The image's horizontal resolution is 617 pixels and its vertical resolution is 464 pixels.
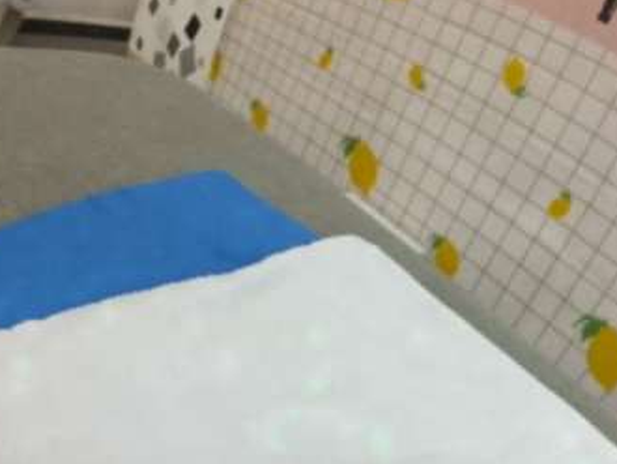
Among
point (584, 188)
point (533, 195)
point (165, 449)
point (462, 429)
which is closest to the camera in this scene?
point (165, 449)

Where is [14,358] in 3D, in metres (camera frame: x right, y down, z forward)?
(-0.119, 0.047, 0.203)

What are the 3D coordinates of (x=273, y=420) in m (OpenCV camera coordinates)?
(-0.015, 0.076, 0.221)

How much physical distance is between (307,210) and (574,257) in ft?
1.871

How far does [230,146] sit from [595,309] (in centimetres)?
62.4

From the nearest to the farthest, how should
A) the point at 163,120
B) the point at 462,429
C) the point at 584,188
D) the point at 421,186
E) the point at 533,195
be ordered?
the point at 462,429 → the point at 163,120 → the point at 584,188 → the point at 533,195 → the point at 421,186

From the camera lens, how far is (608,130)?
76.6 cm

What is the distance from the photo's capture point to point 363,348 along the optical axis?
11.18 inches

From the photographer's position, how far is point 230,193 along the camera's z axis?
0.387 meters

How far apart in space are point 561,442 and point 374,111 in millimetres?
876

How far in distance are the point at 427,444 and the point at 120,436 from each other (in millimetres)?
134

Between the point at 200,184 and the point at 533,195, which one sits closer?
the point at 200,184

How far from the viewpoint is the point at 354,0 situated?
1.096 metres

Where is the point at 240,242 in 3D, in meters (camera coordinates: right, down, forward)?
(-0.040, 0.006, 0.331)

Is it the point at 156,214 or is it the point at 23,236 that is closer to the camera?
the point at 23,236

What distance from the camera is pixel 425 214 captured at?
1.017m

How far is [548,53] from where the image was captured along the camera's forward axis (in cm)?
82.4

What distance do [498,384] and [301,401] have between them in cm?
13.5

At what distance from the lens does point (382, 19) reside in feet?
3.448

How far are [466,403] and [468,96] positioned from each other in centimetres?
76.0

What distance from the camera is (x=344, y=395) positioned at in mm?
249

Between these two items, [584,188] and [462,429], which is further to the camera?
[584,188]

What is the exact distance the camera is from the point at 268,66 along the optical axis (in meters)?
1.291
